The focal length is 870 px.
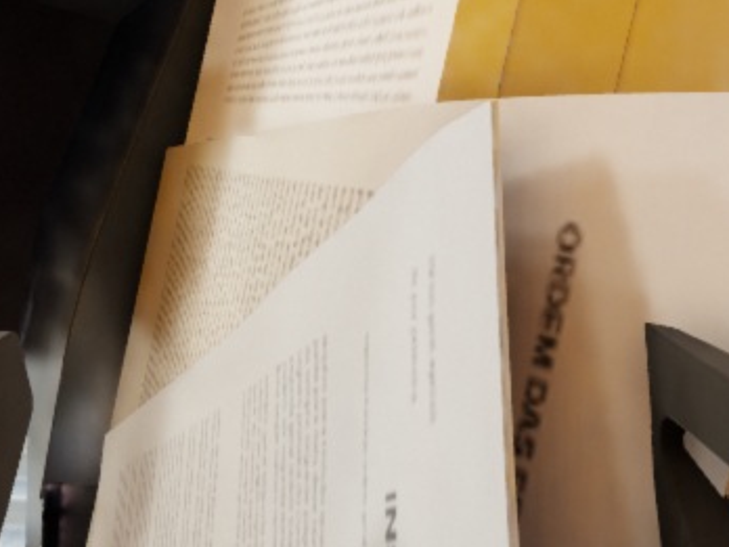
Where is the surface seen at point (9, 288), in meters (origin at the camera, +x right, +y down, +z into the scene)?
(-0.264, 0.011, 0.641)

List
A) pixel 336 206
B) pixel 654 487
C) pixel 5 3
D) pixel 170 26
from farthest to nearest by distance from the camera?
pixel 5 3 → pixel 170 26 → pixel 336 206 → pixel 654 487

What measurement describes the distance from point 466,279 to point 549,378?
23 millimetres

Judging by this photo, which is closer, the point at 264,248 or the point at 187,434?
the point at 264,248

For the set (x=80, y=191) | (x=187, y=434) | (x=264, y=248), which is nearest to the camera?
(x=264, y=248)

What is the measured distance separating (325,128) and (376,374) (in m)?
0.081

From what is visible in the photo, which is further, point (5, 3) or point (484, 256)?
point (5, 3)

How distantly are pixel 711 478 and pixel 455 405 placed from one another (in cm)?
3.3

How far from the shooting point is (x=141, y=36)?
1.574 ft

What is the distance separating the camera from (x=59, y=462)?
0.376 m

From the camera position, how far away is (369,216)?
0.155 meters

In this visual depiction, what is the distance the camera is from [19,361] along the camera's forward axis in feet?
0.412

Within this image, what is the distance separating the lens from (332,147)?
0.198m

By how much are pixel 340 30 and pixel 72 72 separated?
475 mm

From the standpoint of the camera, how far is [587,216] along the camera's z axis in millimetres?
128

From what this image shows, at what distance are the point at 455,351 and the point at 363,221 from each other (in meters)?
0.046

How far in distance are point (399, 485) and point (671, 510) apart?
3.7 centimetres

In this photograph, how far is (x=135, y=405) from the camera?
0.340 meters

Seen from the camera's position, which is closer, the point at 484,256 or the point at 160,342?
the point at 484,256

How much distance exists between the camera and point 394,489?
126mm

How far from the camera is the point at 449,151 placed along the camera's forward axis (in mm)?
130

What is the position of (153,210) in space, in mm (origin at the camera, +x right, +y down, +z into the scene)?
(-92, -28, 377)

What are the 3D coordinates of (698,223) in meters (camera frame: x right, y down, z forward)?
(0.045, -0.007, 0.116)
